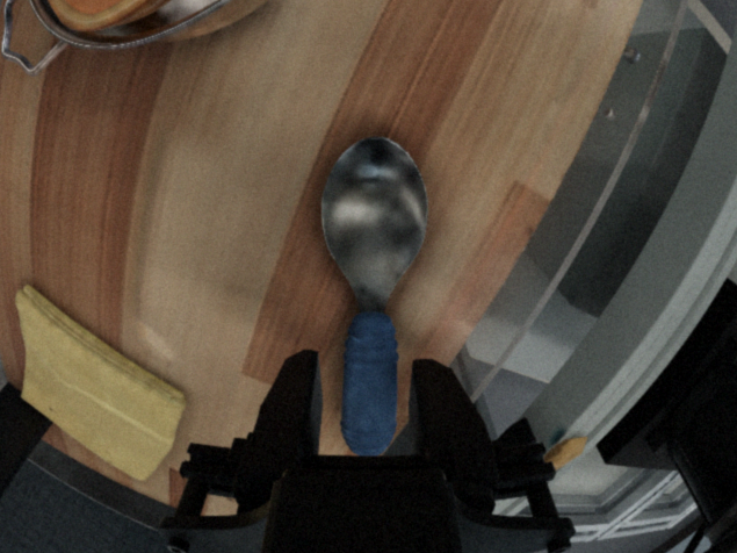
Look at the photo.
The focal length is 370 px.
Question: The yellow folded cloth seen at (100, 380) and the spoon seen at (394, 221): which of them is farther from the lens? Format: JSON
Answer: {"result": "yellow folded cloth"}

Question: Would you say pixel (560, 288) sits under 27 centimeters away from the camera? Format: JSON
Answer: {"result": false}

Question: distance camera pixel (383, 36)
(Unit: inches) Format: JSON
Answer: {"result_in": 3.6}

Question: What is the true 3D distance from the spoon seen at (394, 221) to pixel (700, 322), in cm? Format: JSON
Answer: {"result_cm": 20.1}

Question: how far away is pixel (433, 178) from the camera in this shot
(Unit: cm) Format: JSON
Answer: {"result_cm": 11.2}

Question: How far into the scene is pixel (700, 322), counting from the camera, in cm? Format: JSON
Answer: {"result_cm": 15.8}

